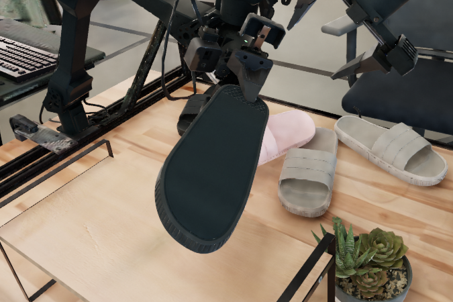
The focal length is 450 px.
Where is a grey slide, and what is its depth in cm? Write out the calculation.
Pixel: (313, 190)
Opposite edges: (282, 166), (334, 175)
Apparent span = √((334 − 282)² + (175 − 166)²) = 53 px
Real span ≈ 9.7 cm
Distance = focal length × real span ÷ apparent span = 450 × 9.7 ÷ 53 = 82.4 cm
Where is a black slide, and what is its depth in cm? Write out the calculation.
Pixel: (219, 173)
Opposite edges: (173, 147), (251, 186)
Apparent span = √((251 − 173)² + (186 − 147)²) = 87 px
Real span ≈ 9.0 cm
Distance = focal length × real span ÷ apparent span = 450 × 9.0 ÷ 87 = 46.6 cm
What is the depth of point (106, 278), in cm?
51.6
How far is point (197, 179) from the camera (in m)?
0.45
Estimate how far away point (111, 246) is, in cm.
55.8
